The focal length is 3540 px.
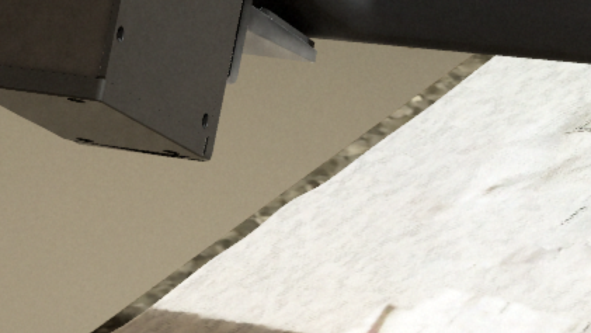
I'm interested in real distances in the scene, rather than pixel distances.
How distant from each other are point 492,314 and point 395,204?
7.9cm

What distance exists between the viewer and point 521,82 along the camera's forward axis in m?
1.326

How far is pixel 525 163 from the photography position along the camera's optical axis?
4.159ft

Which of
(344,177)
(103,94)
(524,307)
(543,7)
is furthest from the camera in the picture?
(344,177)

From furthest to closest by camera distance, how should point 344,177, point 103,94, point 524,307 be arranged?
1. point 344,177
2. point 524,307
3. point 103,94

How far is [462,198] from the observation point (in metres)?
1.242

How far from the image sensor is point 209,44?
98.9 centimetres

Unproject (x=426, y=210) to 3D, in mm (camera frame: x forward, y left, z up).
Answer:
(1234, -46, -15)

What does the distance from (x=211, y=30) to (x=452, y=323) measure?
0.214 meters

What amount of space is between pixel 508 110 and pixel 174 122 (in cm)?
35.0

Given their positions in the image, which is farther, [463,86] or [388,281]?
[463,86]

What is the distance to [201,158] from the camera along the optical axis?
997 mm

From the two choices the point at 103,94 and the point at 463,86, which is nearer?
the point at 103,94

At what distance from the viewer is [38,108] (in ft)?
3.151

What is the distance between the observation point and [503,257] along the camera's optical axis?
1.207 m

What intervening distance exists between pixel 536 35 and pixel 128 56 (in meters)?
0.171

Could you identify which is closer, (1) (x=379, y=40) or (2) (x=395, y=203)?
(1) (x=379, y=40)

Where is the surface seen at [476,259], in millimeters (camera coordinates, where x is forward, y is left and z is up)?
(1205, -62, -32)

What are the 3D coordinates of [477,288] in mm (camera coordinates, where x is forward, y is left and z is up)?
(1189, -61, -41)

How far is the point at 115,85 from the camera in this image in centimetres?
93.3

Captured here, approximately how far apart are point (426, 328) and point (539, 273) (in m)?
0.056

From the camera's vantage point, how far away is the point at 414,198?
124.2cm

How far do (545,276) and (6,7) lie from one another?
12.40 inches
